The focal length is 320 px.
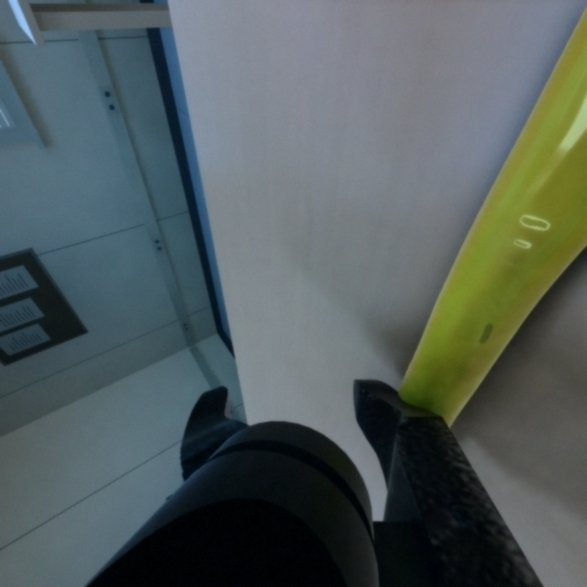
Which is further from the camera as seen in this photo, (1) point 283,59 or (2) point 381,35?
(1) point 283,59

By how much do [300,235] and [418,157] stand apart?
5.4 cm

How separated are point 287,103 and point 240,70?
1.07 inches

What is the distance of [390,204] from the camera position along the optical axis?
7.3 cm

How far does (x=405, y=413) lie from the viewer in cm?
6.4

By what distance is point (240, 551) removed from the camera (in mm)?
24

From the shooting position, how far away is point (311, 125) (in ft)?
0.279

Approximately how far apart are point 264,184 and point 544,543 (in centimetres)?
13.0

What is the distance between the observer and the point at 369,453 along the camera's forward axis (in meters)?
0.135

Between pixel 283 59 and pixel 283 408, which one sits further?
pixel 283 408

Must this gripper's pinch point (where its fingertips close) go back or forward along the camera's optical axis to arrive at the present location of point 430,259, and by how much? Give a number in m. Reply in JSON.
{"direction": "back", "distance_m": 0.023}

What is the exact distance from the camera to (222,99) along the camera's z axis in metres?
0.121

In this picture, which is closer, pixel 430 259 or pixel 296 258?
pixel 430 259

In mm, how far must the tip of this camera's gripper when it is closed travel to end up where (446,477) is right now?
49

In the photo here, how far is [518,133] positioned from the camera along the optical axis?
0.157 ft

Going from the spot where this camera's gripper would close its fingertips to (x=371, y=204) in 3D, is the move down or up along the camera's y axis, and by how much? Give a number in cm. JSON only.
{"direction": "up", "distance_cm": 4.9}

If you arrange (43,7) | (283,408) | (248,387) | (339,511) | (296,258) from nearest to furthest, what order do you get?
1. (339,511)
2. (296,258)
3. (283,408)
4. (248,387)
5. (43,7)

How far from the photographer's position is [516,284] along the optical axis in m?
0.043

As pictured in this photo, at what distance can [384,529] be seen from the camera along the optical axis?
0.148 feet

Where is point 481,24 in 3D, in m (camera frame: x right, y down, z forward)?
(0.027, -0.039, 0.046)

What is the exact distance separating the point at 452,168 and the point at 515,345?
3.6 centimetres

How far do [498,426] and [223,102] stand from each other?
5.33 inches

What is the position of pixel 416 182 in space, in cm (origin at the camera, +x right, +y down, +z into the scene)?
(2.5, -2.3, 6.5)

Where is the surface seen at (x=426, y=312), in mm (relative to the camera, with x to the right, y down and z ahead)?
(32, 5, 77)

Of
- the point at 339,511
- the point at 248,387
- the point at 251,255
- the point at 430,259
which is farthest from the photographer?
the point at 248,387

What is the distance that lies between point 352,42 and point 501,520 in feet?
0.284

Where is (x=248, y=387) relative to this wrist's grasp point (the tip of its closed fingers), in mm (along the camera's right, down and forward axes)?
(-46, 63, 208)
